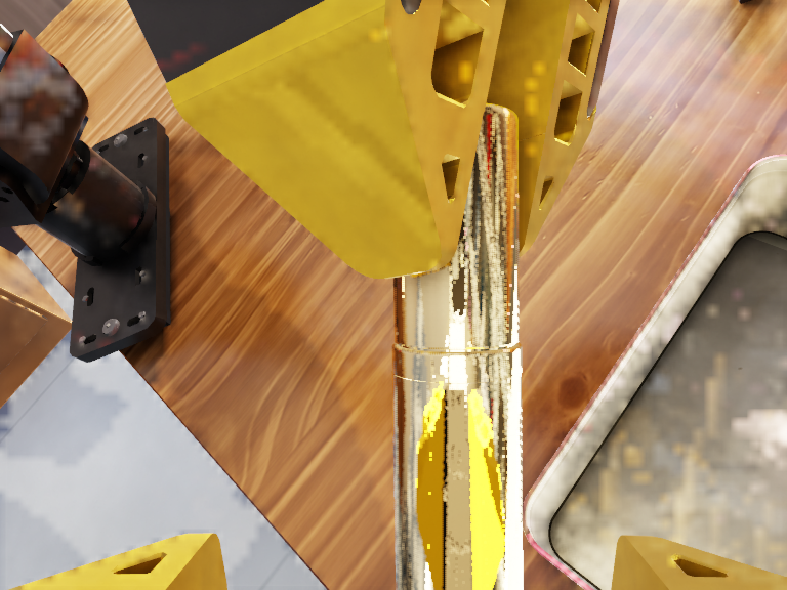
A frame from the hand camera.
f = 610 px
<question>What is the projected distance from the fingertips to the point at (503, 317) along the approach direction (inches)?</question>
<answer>0.6 inches</answer>
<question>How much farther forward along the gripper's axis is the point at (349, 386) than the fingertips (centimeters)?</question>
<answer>22.2 centimeters</answer>
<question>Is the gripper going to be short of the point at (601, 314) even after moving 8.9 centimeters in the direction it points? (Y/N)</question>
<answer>Y</answer>
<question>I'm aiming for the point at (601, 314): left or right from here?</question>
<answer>right</answer>
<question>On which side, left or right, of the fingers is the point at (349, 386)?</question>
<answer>left</answer>
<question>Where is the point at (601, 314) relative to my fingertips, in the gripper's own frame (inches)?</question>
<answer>3.6 inches to the right, 2.2 inches down, 8.3 inches forward</answer>
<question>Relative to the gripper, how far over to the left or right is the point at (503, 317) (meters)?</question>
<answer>0.013 meters to the right</answer>
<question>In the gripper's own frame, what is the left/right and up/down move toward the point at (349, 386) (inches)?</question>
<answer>1.4 inches to the left, 4.2 inches down</answer>
